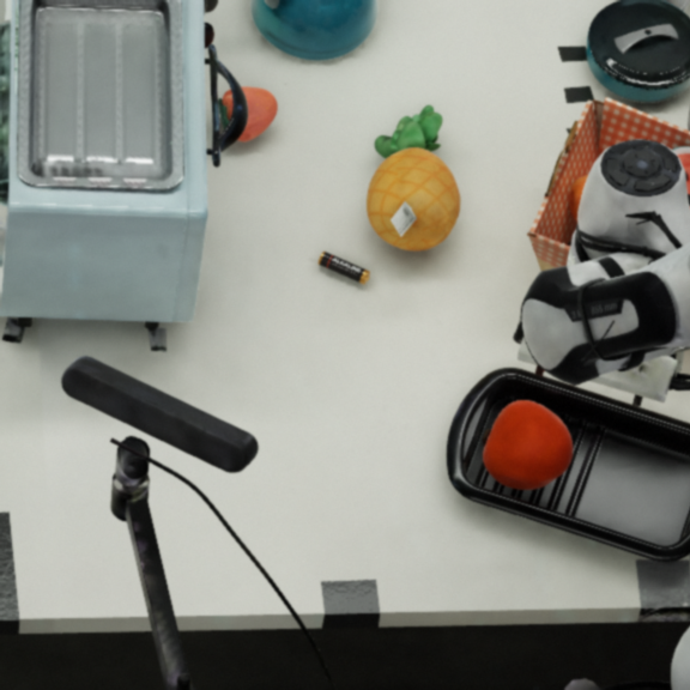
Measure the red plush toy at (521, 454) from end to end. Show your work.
Real span ≈ 8.1 cm
Edges: (500, 483), (554, 413)
Apparent span = sqrt((554 - 500)^2 + (483 - 413)^2) = 88 px
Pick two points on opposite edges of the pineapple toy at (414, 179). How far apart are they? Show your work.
Real span ≈ 8.1 cm
Edges: (368, 190), (451, 171)
Apparent span = sqrt((451 - 368)^2 + (190 - 171)^2) = 85 px
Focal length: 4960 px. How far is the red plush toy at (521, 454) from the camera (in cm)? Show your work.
Depth = focal length * real span / apparent span = 4960 * 8.1 / 88 = 456.5 cm
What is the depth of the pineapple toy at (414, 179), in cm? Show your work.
Depth = focal length * real span / apparent span = 4960 * 8.1 / 85 = 472.7 cm
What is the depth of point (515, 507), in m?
4.521
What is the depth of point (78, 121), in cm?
449.1
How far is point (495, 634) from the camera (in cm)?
537.2
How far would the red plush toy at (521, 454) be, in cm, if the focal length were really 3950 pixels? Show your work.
Depth = focal length * real span / apparent span = 3950 * 8.1 / 88 = 363.6 cm
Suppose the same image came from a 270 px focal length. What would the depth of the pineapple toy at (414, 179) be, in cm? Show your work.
Depth = focal length * real span / apparent span = 270 * 8.1 / 85 = 25.7 cm
